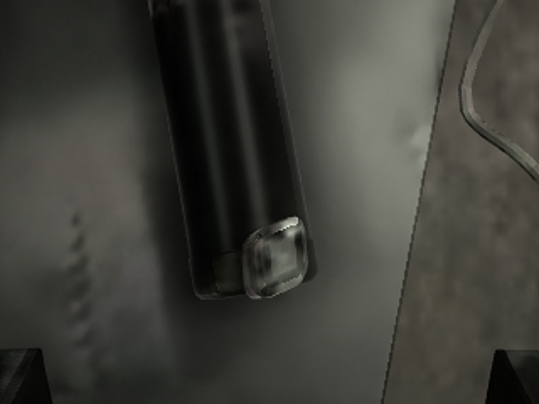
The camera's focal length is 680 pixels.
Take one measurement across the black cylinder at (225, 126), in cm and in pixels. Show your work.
Actual size: about 3.8 cm
Edge pixels: (170, 135), (289, 116)
Size in the image = sqrt((289 - 170)^2 + (135 - 116)^2) = 121 px
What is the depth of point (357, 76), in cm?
24.8
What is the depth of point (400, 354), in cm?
104.9
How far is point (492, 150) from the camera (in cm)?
108.2
